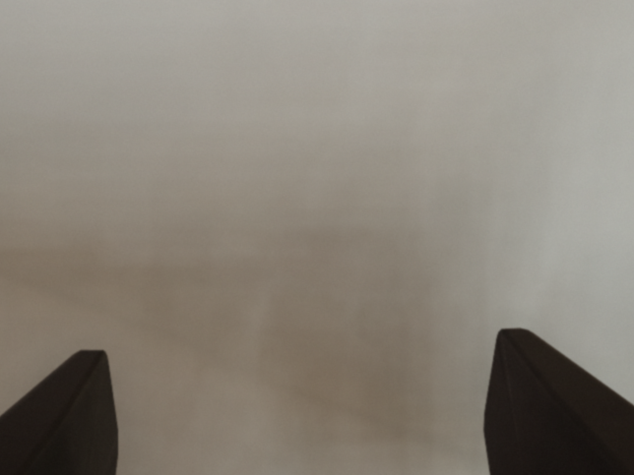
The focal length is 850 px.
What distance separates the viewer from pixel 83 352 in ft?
0.28

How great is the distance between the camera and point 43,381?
7.9 centimetres

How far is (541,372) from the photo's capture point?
0.245 ft

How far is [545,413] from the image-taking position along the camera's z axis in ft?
0.24

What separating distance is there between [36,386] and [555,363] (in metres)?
0.05

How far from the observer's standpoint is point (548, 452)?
7.2 centimetres

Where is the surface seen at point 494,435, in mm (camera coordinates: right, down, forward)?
(18, 20, 90)

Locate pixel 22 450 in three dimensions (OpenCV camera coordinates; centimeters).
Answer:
(-2.2, 1.6, 6.5)

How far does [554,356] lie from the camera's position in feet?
0.26

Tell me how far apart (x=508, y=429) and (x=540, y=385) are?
0.01m

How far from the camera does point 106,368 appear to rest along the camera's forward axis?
0.09 meters

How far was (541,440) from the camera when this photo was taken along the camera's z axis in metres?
0.07

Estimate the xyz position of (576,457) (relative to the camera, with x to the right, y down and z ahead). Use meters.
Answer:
(0.019, 0.016, 0.066)

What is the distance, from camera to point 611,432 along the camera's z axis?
0.06m

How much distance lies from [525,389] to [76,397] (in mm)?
40
